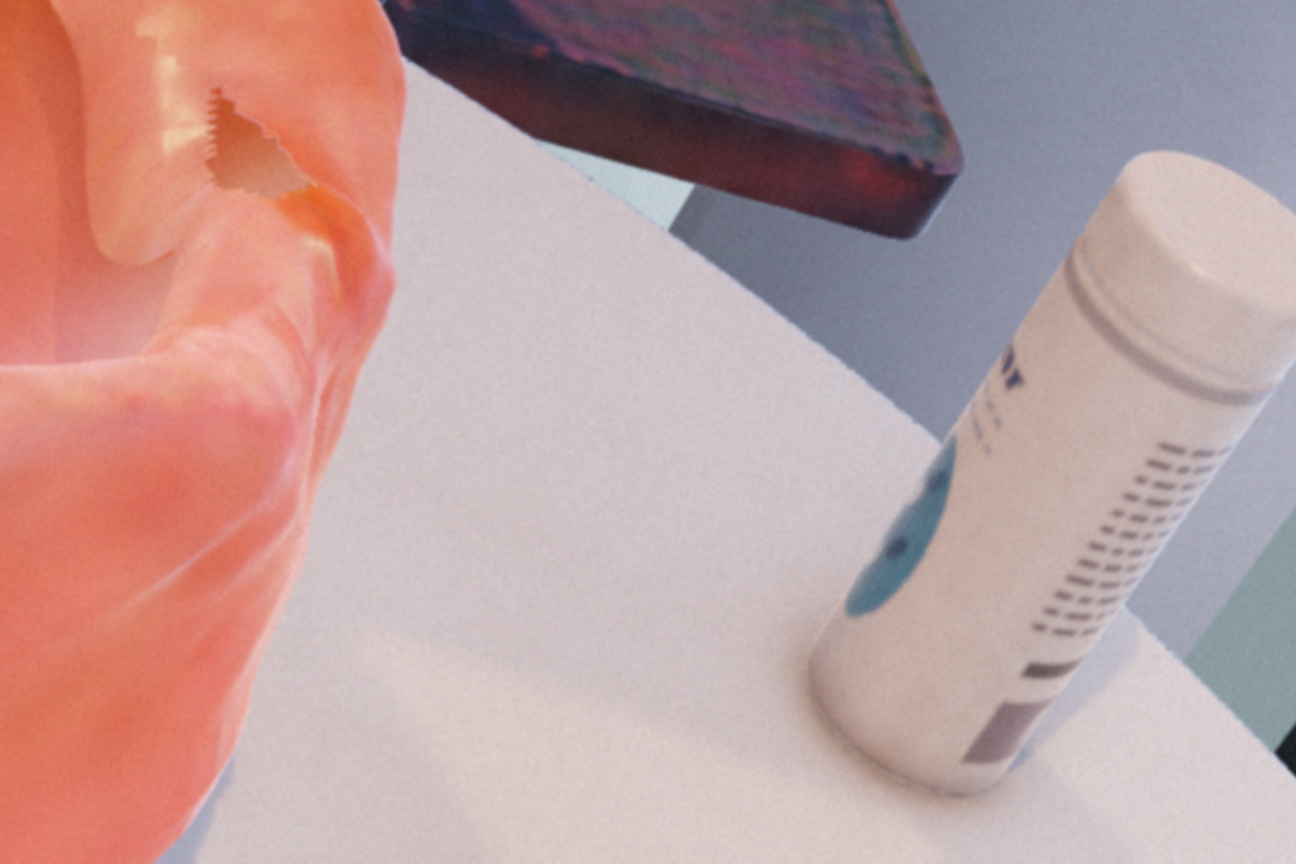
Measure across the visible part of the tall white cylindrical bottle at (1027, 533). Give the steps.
True span ≈ 4.1 cm
Edges: (928, 466), (1125, 600)
Apparent span = √((1125 − 928)² + (600 − 466)²) = 238 px
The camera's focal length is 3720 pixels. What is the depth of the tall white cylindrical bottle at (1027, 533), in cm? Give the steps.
Distance = focal length × true span / apparent span = 3720 × 4.1 / 238 = 64.1 cm
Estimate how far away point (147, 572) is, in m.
0.404
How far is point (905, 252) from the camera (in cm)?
250.2
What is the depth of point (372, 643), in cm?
61.0
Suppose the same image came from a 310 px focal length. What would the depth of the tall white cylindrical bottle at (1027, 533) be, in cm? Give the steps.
Distance = focal length × true span / apparent span = 310 × 4.1 / 238 = 5.3 cm
